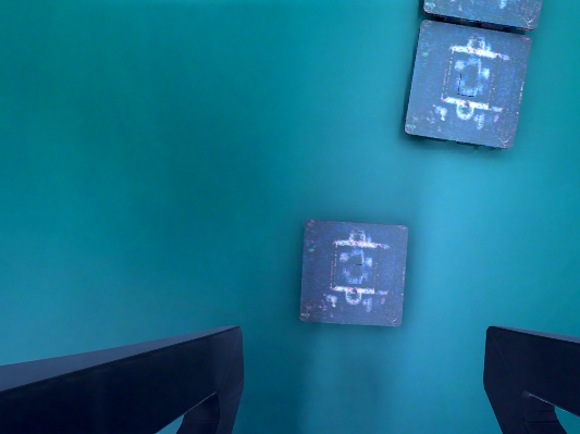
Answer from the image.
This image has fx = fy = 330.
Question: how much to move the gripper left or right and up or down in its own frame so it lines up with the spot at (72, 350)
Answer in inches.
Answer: It's 4.4 in to the left and 1.2 in down in the gripper's frame.

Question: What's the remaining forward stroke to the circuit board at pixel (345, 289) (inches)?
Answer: Around 2.0 in to go.

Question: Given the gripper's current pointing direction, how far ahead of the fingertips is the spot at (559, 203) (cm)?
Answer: Around 5.5 cm to go.

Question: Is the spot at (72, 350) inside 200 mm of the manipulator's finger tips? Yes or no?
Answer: Yes.

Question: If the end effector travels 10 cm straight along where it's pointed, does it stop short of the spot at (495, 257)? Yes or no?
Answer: No.

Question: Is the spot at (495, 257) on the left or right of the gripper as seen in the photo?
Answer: The spot at (495, 257)? right.

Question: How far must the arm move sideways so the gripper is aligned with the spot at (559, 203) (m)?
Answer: About 0.077 m to the right.

